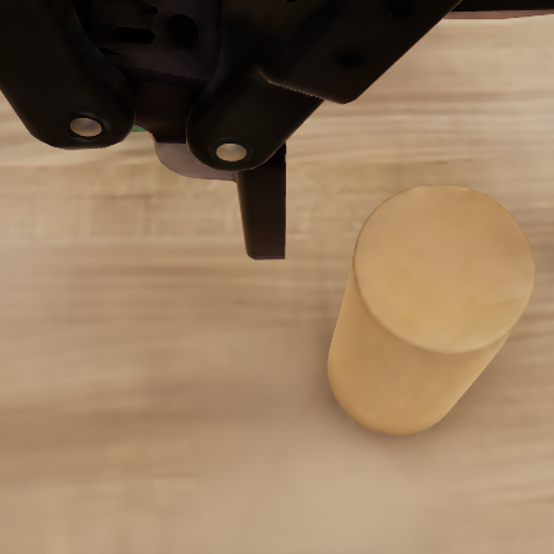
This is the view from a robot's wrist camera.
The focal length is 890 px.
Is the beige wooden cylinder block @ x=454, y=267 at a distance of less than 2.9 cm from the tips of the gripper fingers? Yes.
